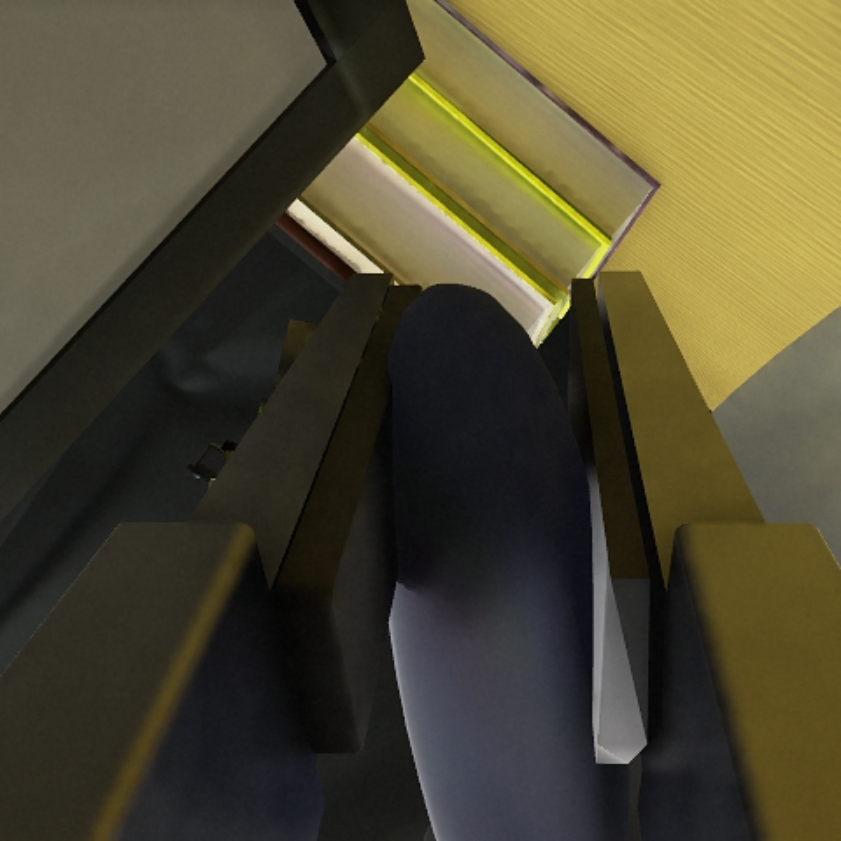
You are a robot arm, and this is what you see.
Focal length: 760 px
### After a 76cm push forward along its pointing axis, is the end effector still shy of the dark purple book at pixel <442, 34>? Return JSON.
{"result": false}

### What's the lateral misalignment of the dark purple book at pixel <442, 34> relative to the jaws, in centimetres? Return JSON. Positive means right.
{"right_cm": -3.8}

